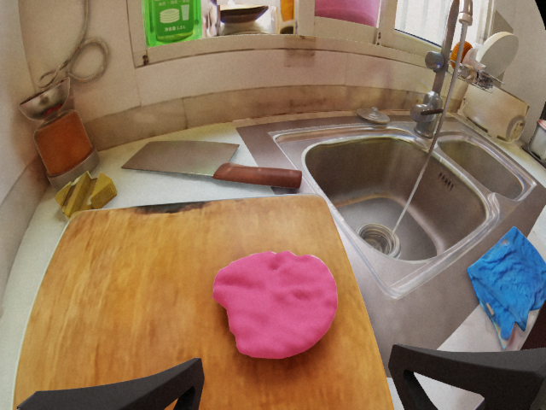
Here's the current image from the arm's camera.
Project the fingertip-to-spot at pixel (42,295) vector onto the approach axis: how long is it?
5.3 cm

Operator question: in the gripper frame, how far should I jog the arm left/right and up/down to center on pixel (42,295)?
left: 24.1 cm, then down: 1.6 cm

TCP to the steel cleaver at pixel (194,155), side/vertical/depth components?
left: 13.5 cm, then up: 15.2 cm, then forward: 26.3 cm

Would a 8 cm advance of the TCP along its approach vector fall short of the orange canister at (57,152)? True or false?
true

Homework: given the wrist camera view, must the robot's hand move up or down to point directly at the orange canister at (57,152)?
up

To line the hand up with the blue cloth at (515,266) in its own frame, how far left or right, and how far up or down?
right: 32.2 cm, then down: 1.1 cm

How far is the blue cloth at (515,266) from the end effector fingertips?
33.8 cm

